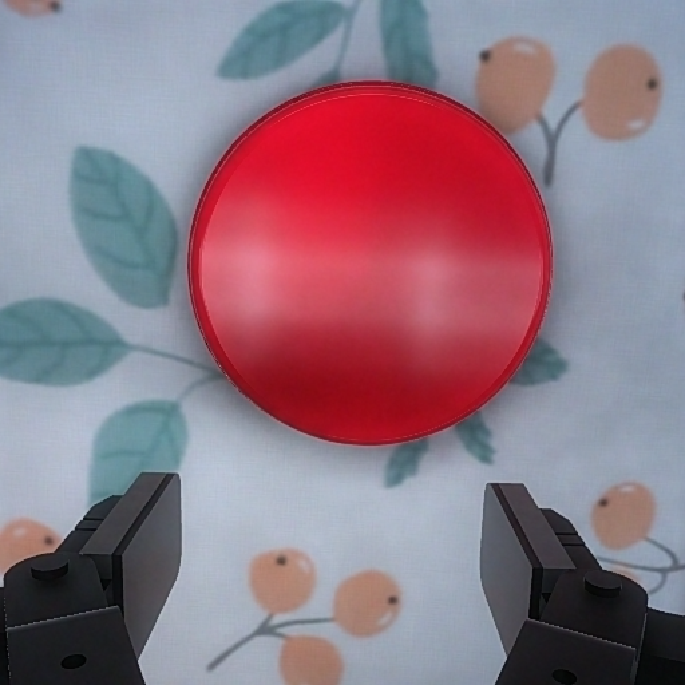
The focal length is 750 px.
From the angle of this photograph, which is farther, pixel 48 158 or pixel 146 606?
pixel 48 158

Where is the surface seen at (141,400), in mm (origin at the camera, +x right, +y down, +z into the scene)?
(-58, 17, 213)

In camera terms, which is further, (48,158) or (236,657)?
(236,657)

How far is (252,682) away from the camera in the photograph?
0.233m

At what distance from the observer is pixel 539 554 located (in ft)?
0.379

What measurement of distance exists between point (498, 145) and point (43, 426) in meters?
0.148

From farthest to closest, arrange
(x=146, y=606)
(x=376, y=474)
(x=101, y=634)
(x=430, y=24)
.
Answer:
(x=376, y=474)
(x=430, y=24)
(x=146, y=606)
(x=101, y=634)

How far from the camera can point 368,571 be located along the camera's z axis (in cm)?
22.4

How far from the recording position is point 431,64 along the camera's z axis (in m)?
0.193

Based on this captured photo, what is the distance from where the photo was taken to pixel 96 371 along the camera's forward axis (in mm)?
211

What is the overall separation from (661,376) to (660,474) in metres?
0.029

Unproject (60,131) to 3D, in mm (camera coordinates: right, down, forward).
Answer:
(-75, -56, 197)

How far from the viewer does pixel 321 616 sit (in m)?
0.227

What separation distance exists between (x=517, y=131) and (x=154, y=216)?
3.92 inches

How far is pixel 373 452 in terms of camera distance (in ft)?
0.709

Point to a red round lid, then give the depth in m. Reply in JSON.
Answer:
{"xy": [307, 245], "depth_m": 0.189}

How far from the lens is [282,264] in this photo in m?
0.190

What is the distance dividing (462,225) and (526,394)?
5.5 centimetres
